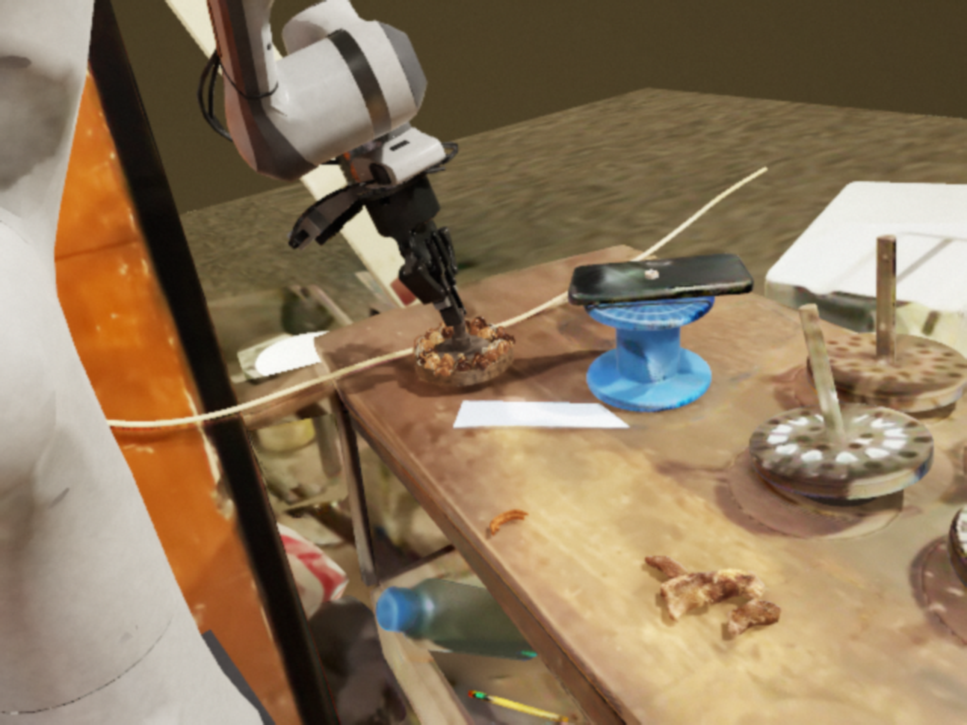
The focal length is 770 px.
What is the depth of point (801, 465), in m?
0.64
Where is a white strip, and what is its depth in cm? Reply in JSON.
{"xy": [583, 411], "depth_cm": 82.6}
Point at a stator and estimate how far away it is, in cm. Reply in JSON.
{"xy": [466, 343], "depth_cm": 91.3}
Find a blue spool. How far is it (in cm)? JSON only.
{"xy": [664, 376], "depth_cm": 83.0}
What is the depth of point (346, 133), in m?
0.69
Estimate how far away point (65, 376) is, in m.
0.30
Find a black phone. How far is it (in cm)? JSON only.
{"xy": [602, 283], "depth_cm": 81.8}
